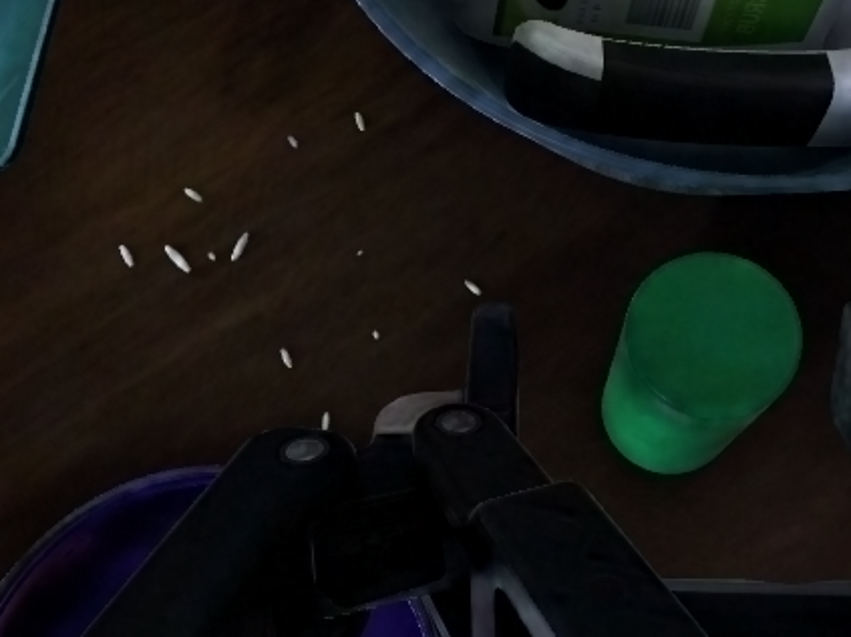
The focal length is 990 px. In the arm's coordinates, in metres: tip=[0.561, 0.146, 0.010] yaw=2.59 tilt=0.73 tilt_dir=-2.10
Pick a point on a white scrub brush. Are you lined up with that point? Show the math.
White scrub brush: at (827, 13)
Spot straight below the gripper: (637, 411)
Offset right in the image ~ 0.044 m
Offset up in the image ~ 0.086 m
Image right, in the arm's axes = (cos(yaw), sin(yaw)) = (cos(2.59), sin(2.59)) = (-0.852, 0.524)
Image up, in the arm's axes = (-sin(yaw), cos(yaw)) = (-0.524, -0.852)
Move = offset right * image right + offset up * image up = 0.044 * (-0.852, 0.524) + 0.086 * (-0.524, -0.852) = (-0.083, -0.050) m
Goal = tip + move = (0.561, 0.146) + (-0.083, -0.050) = (0.478, 0.096) m
Distance to move = sqrt((-0.083)**2 + (-0.050)**2) = 0.097 m
Lined up (within 0.02 m)? 0.097 >= 0.02, so no
